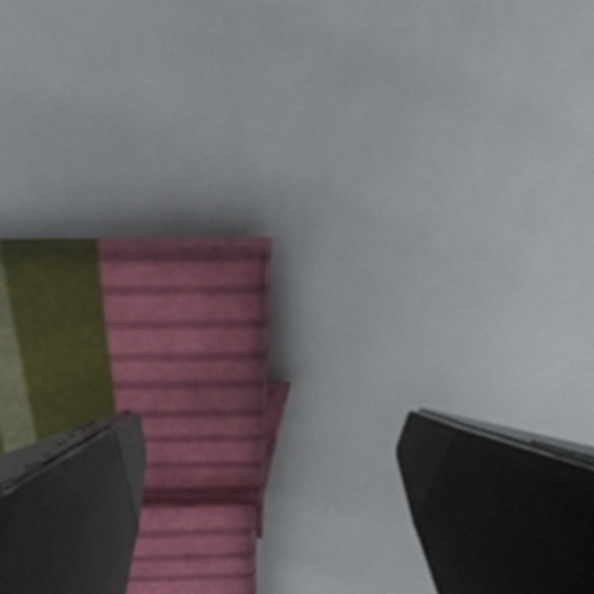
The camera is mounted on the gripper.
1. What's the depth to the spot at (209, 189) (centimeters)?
10.6
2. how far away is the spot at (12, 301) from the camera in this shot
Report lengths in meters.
0.100
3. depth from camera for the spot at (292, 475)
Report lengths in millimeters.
134
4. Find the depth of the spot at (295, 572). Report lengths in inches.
5.8
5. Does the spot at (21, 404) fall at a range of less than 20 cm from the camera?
yes
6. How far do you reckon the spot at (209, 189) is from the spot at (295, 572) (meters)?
0.108
